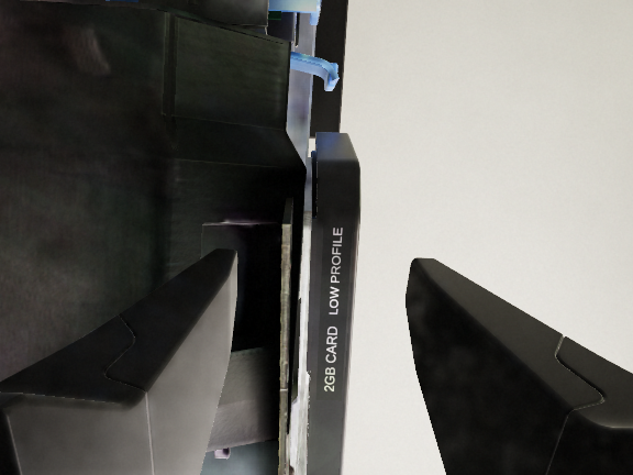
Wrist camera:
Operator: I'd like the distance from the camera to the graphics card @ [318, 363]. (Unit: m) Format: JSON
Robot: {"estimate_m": 0.124}
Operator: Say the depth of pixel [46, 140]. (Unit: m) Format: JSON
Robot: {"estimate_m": 0.105}
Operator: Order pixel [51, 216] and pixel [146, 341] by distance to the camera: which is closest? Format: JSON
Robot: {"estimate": "pixel [146, 341]"}
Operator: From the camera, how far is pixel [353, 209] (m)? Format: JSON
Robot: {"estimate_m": 0.111}
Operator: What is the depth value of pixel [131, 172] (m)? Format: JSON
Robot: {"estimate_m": 0.107}
